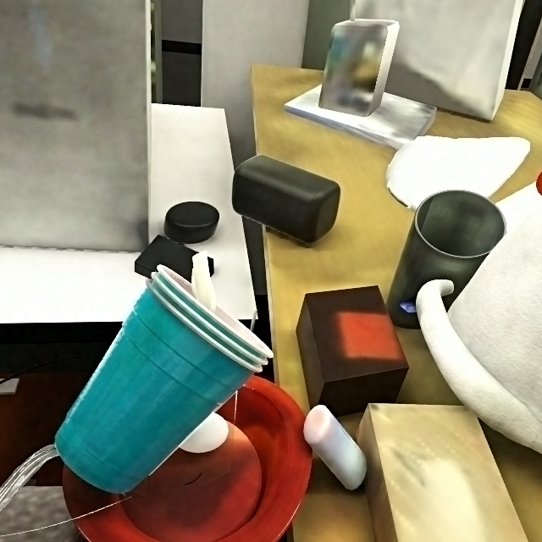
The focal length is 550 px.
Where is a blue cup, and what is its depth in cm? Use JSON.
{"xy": [174, 317], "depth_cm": 31.8}
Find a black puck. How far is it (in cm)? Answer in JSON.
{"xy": [182, 227], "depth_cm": 82.9}
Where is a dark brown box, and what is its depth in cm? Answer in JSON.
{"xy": [359, 375], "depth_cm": 45.3}
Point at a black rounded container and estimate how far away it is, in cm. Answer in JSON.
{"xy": [266, 183], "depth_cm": 66.8}
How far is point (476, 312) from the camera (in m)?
0.457
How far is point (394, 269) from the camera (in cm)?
67.4
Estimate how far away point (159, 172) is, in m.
1.030
